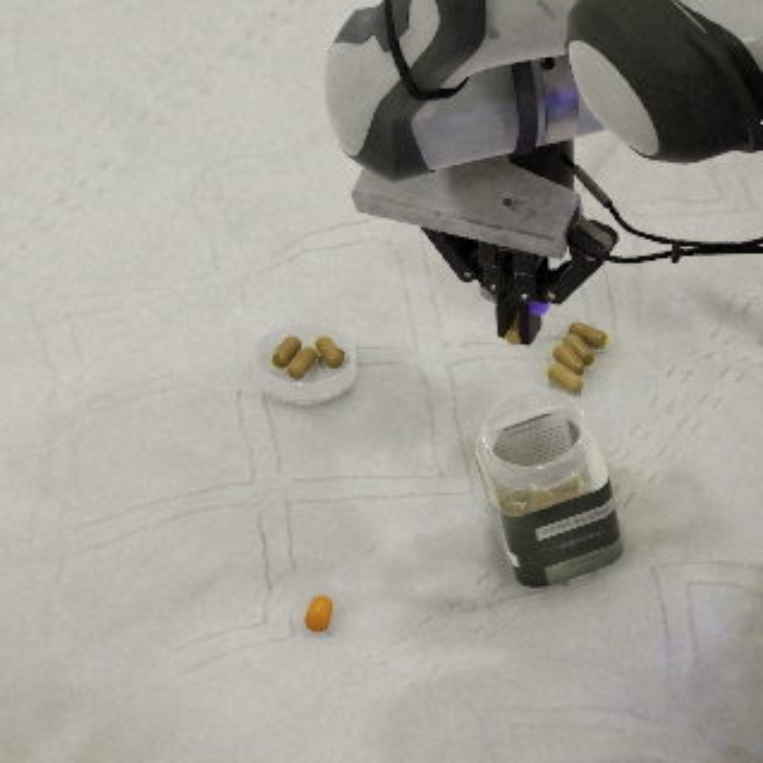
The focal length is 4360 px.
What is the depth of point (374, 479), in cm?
271.5
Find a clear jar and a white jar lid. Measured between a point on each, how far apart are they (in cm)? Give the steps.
Clear jar: pixel (575, 517), depth ≈ 261.3 cm
White jar lid: pixel (319, 383), depth ≈ 275.2 cm
Offset across the image ≈ 16.8 cm
Depth offset = 275.2 - 261.3 = 13.9 cm
Straight-line distance = √(offset across the image² + depth offset²) = √(16.8² + 13.9²) = 21.8 cm
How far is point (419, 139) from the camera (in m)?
2.448
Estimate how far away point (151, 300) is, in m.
2.870
